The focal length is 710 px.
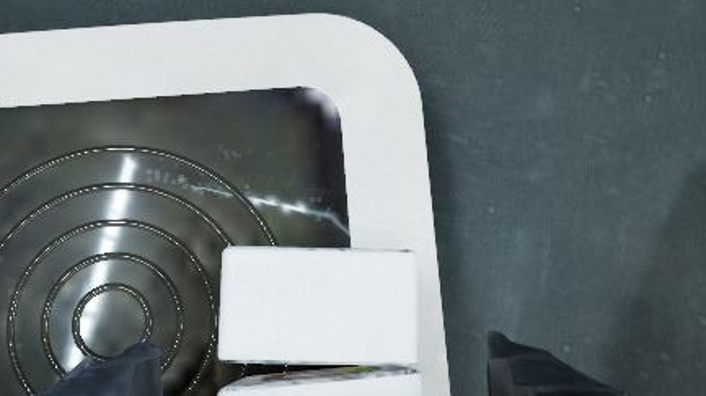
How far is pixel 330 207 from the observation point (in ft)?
0.562

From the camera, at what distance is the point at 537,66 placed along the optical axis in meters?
0.216

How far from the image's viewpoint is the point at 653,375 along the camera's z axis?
20.1 cm

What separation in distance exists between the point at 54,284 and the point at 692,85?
188 millimetres

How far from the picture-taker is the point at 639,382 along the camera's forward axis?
20.1 centimetres

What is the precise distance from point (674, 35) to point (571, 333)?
0.315 ft

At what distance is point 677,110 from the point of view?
0.707 ft

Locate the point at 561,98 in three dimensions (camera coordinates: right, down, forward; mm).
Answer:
(62, -30, 215)

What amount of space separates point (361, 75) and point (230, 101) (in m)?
0.033

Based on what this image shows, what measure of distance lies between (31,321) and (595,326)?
0.150 meters

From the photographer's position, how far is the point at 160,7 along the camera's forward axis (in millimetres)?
215

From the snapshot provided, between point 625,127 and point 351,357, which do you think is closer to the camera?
point 351,357

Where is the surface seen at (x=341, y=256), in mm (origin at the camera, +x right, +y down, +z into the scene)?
(-2, 11, 132)

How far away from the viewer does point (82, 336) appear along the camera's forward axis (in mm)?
163

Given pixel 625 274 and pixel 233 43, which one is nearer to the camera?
pixel 233 43

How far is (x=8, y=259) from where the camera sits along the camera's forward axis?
16.6cm

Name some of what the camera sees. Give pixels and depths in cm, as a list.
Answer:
- white rectangular block (351,313): 13.0 cm

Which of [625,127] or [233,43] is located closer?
[233,43]
